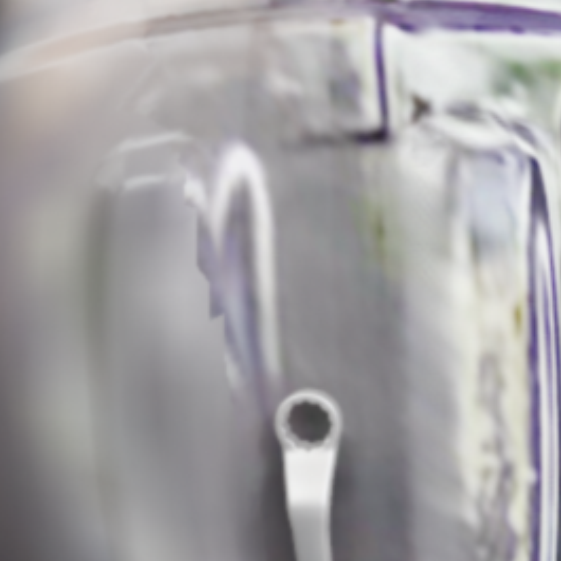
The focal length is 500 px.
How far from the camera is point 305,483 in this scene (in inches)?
5.01

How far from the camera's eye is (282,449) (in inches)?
5.39

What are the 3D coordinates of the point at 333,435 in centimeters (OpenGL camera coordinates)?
(1.4, -4.3, -13.3)

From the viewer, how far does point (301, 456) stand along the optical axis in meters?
0.133

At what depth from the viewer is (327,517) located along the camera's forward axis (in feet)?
0.402

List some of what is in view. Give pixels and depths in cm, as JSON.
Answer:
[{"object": "silver ring wrench", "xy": [301, 485], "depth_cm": 12.7}]

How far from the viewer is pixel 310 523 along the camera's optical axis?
0.122 m

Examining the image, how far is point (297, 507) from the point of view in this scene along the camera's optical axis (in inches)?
4.88

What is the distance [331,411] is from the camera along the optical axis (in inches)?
5.27

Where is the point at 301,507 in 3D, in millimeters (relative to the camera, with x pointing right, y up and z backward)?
(4, -60, -124)

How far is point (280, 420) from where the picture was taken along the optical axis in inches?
5.38
